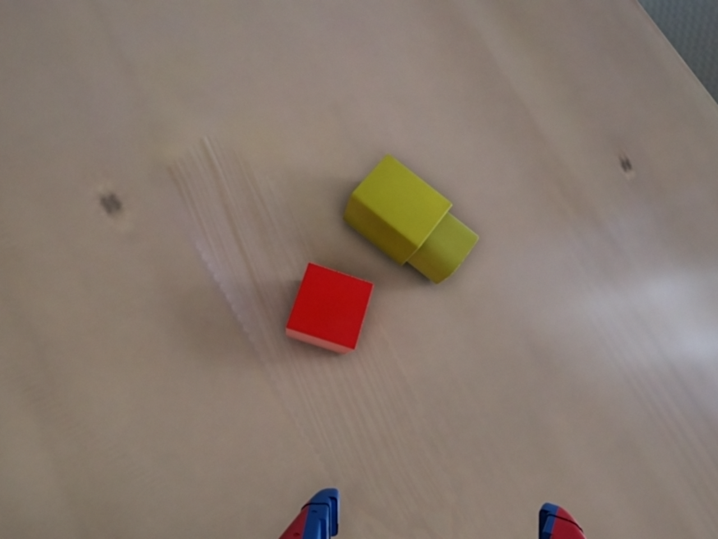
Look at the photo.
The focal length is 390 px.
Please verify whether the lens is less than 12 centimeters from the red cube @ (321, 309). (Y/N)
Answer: N
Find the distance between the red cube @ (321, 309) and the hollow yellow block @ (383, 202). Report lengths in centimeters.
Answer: 5.8
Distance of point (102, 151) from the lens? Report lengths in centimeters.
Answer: 20.2
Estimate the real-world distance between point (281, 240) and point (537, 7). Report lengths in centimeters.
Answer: 25.6
